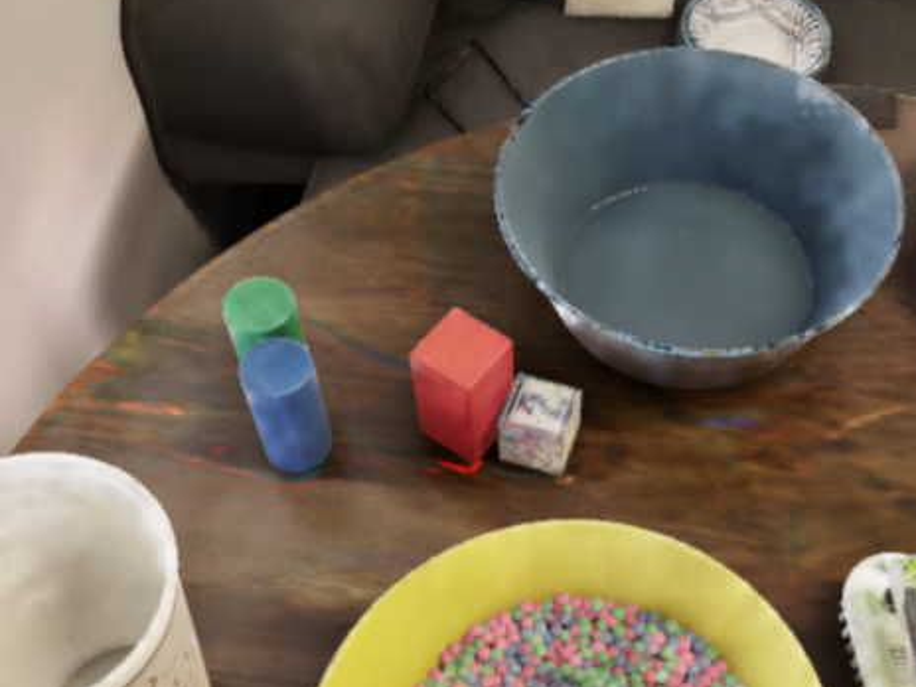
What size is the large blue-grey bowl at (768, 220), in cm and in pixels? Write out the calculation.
Actual span ≈ 15.9 cm
Edges: (596, 63), (805, 342)
Span in pixels = sqrt((805 - 596)^2 + (342 - 63)^2) = 349 px
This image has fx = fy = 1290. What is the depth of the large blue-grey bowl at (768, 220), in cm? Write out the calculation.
Depth = focal length * actual span / span in pixels = 1290 * 15.9 / 349 = 58.8 cm
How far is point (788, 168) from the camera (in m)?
0.615
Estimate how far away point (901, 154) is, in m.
0.660
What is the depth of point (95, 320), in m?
1.455
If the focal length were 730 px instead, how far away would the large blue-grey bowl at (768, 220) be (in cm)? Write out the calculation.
Depth = focal length * actual span / span in pixels = 730 * 15.9 / 349 = 33.3 cm
